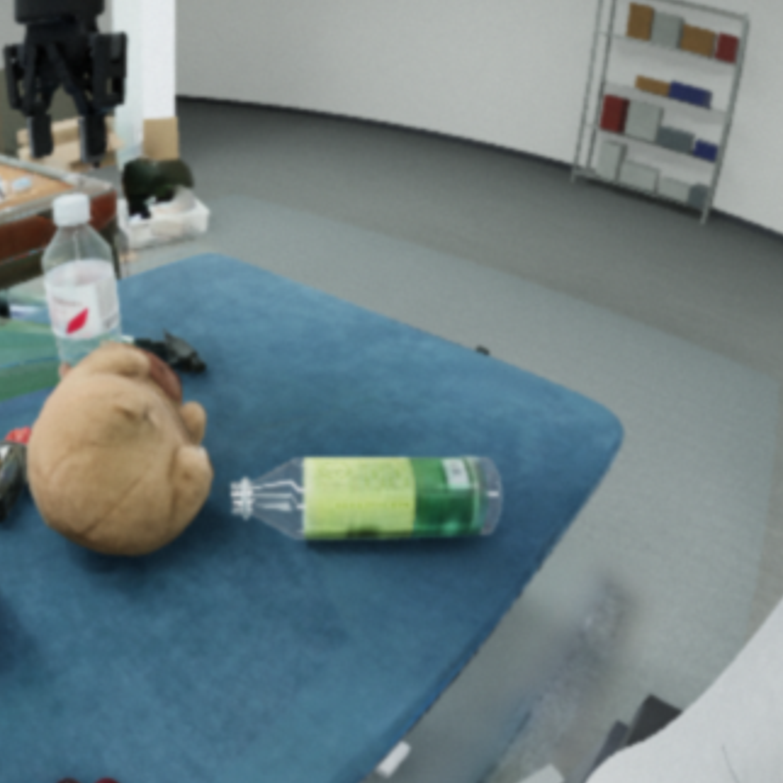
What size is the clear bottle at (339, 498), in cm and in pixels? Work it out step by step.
Actual size: about 20.9 cm
Endpoints: (231, 498), (502, 498)
Apparent size = 502 - 231 = 271 px
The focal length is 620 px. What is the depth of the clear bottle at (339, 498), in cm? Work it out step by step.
Depth = focal length * actual size / apparent size = 620 * 20.9 / 271 = 47.8 cm
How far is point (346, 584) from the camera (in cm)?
44.9
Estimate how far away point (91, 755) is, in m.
0.315
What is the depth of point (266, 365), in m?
0.700
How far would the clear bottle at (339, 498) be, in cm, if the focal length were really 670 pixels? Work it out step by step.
Depth = focal length * actual size / apparent size = 670 * 20.9 / 271 = 51.7 cm
